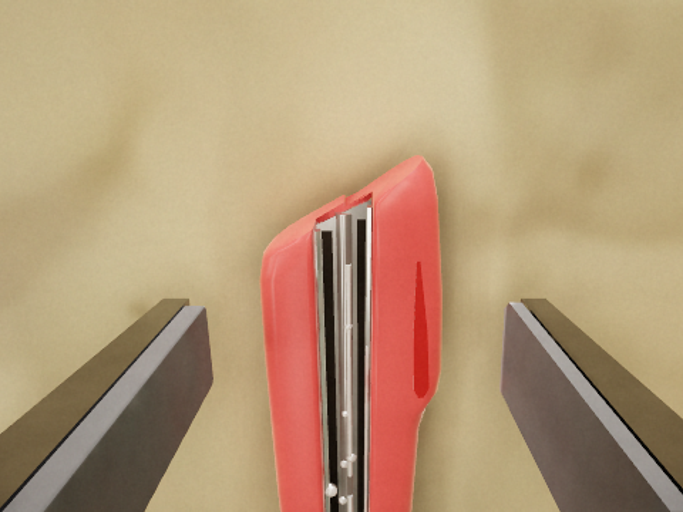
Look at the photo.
* **the red utility knife at (380, 333) observed depth:** 8cm
* **3D dist pixel (69, 175) to pixel (30, 381):** 5cm
* **camera proximity pixel (569, 158) vs pixel (30, 381):** Pixel (569, 158)
* **real distance the red utility knife at (380, 333) to pixel (221, 73):** 5cm
